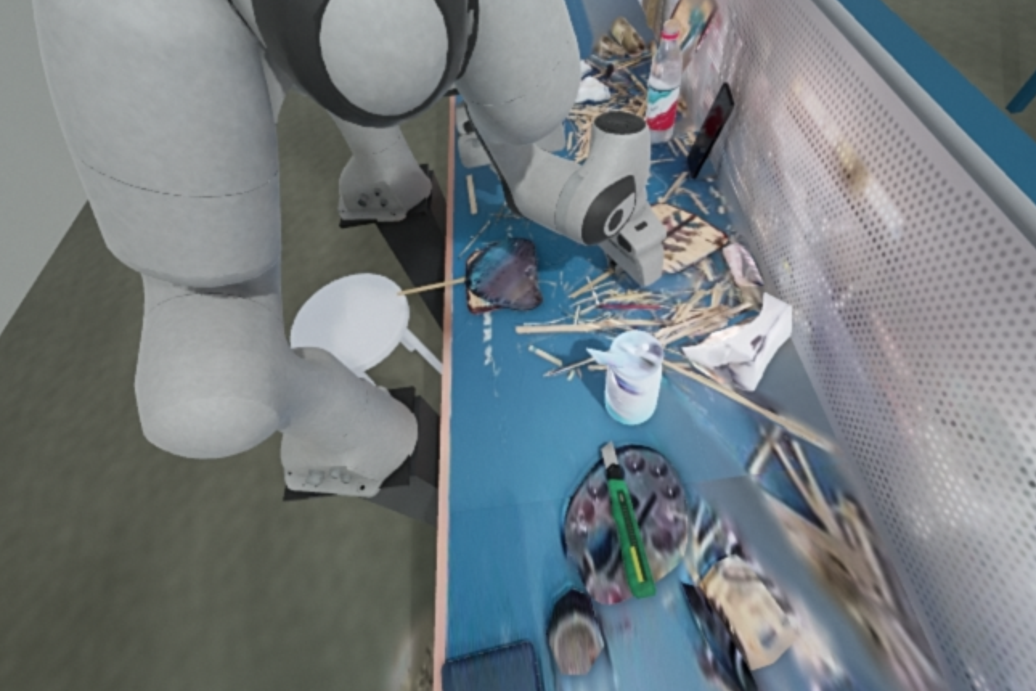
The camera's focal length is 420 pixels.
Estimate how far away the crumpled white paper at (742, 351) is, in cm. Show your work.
Physical span ≈ 15.8 cm
Endpoints: (708, 375), (791, 319)
Apparent span = √((791 - 708)² + (375 - 319)²) = 100 px
Distance from the camera = focal length · physical span / apparent span = 420 · 15.8 / 100 = 66.4 cm
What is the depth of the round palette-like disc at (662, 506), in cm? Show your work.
Physical span ≈ 7.5 cm
Endpoints: (634, 515), (685, 499)
Apparent span = √((685 - 634)² + (515 - 499)²) = 53 px
Distance from the camera = focal length · physical span / apparent span = 420 · 7.5 / 53 = 59.4 cm
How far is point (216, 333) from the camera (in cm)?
36.2
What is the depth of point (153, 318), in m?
0.367
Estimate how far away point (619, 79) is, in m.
1.082
